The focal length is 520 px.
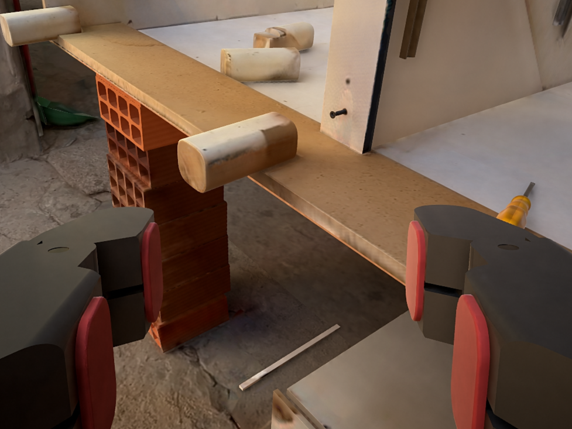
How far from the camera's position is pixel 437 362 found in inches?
36.15

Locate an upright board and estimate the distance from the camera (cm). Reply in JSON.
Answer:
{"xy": [358, 7], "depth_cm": 53.9}

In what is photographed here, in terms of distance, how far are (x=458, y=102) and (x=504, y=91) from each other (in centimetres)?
12.2

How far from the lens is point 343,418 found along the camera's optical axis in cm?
81.0

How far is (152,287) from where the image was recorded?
0.187 meters

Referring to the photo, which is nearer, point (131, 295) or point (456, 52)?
point (131, 295)

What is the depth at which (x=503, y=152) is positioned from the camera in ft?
2.223

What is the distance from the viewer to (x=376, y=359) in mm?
914

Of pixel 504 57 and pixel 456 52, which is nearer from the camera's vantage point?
pixel 456 52

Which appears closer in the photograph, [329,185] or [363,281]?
[329,185]

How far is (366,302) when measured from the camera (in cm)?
150.9

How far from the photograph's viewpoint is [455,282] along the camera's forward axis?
17.5 centimetres

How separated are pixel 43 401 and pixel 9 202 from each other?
197.0 cm

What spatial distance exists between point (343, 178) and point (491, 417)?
1.457ft

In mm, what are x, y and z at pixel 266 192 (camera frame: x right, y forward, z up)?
(-74, 1957, 81)

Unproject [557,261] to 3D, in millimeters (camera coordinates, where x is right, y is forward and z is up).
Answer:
(74, 143, -13)

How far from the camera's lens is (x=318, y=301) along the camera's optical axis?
4.925 feet

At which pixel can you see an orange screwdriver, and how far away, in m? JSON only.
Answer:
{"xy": [522, 206], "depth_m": 0.486}

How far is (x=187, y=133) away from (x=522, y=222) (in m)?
0.403
